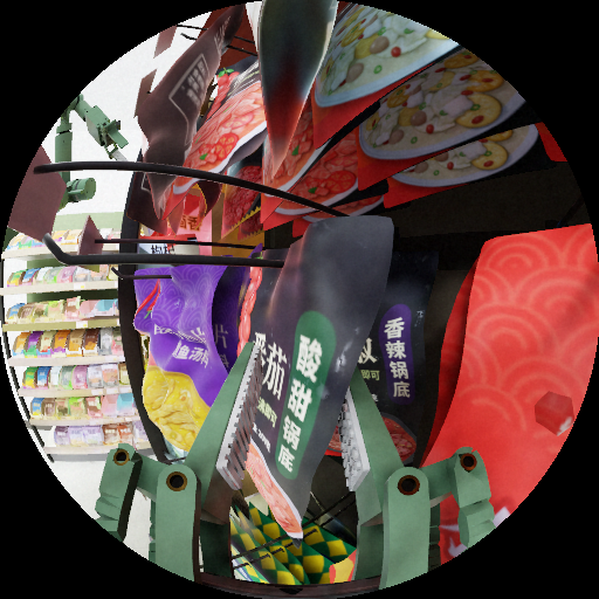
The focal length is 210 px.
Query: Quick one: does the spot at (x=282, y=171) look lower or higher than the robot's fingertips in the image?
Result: Higher
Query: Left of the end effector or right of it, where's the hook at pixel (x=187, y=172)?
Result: Left
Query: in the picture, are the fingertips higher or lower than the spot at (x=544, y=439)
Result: Higher
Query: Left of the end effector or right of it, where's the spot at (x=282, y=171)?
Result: Left
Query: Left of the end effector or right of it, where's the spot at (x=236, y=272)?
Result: Left
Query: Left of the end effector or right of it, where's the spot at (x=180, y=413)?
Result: Left
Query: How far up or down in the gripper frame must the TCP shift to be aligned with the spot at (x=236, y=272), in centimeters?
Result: Up: 2.6 cm
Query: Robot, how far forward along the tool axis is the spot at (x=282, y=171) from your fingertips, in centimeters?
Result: Around 7.6 cm
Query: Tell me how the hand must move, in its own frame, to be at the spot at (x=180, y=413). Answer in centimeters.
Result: Left: 14.3 cm, down: 13.0 cm and forward: 5.0 cm
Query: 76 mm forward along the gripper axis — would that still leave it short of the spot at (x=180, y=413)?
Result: No
